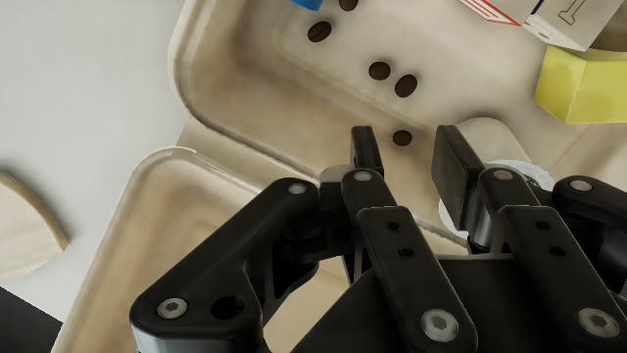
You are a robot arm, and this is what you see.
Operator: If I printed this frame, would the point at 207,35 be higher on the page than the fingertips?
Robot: Yes.
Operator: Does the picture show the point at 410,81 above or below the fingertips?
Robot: In the picture, the point at 410,81 is above the fingertips.
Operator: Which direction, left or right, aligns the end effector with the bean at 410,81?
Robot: Confirmed: right.
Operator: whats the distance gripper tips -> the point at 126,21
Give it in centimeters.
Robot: 14.1 cm from the fingertips.
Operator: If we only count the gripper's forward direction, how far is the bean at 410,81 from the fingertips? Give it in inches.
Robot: 2.4 in more.
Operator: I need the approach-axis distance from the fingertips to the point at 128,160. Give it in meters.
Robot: About 0.071 m, forward only.
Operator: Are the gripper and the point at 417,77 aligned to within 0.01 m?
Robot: No.
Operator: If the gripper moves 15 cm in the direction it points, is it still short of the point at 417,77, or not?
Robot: No.
